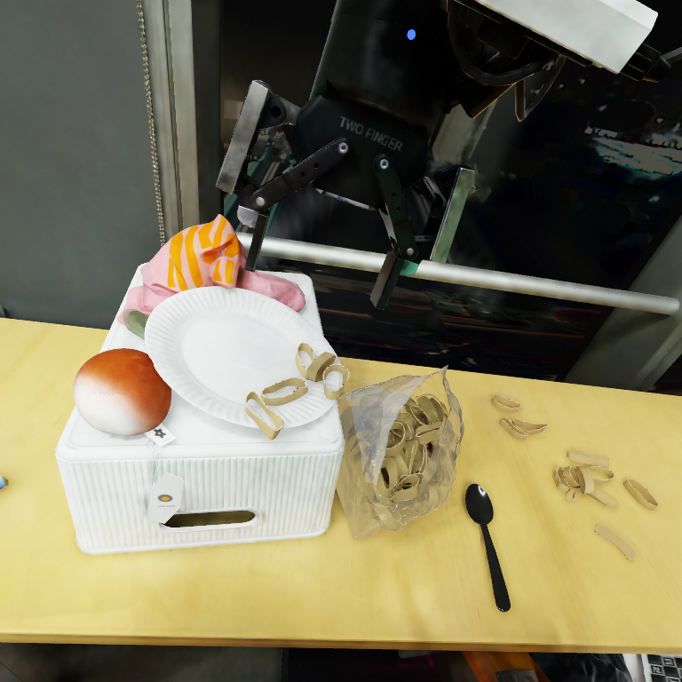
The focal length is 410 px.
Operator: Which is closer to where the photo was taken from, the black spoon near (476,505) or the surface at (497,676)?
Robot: the surface at (497,676)
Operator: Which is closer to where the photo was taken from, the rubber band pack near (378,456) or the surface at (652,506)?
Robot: the rubber band pack near (378,456)
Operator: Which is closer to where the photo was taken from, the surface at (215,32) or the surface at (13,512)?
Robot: the surface at (13,512)
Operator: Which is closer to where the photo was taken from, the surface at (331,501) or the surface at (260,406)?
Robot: the surface at (260,406)
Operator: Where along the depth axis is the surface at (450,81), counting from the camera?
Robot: 21.9 cm
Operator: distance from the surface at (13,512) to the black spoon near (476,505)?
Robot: 57.8 cm
